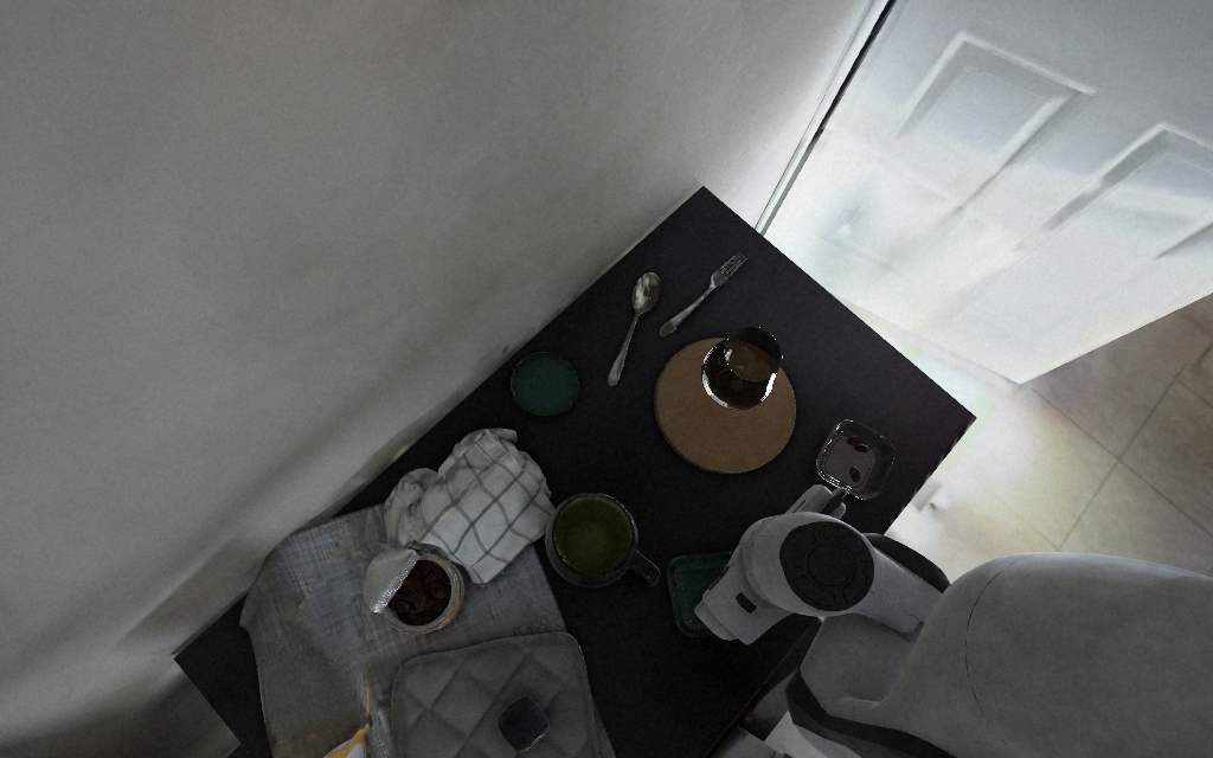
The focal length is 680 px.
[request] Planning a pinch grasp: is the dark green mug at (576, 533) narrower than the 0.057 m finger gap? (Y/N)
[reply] N
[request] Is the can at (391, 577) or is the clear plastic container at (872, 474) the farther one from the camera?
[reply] the clear plastic container
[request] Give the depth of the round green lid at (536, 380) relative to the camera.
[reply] approx. 0.884 m
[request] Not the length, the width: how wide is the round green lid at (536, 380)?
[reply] approx. 0.088 m
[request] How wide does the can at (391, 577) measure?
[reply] approx. 0.111 m
